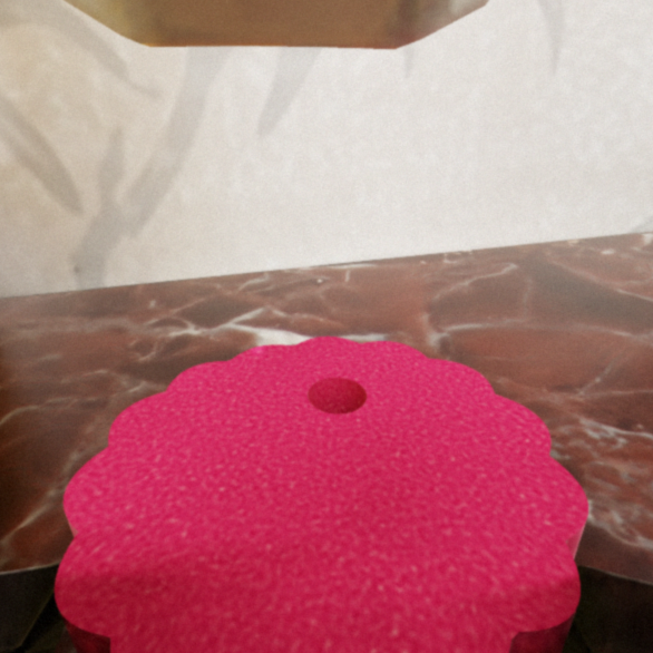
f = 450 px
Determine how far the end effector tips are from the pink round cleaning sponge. Approx. 1.1 inches.
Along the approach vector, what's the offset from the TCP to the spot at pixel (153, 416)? Approx. 0.9 inches.
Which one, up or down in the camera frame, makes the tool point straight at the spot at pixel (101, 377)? Up.
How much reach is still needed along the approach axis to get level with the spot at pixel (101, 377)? Approx. 4.2 inches.
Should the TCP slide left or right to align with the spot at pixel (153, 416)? Left.
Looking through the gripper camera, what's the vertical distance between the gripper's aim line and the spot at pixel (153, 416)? Up: 1.4 inches.
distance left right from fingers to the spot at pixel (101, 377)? Left: 3.7 inches.
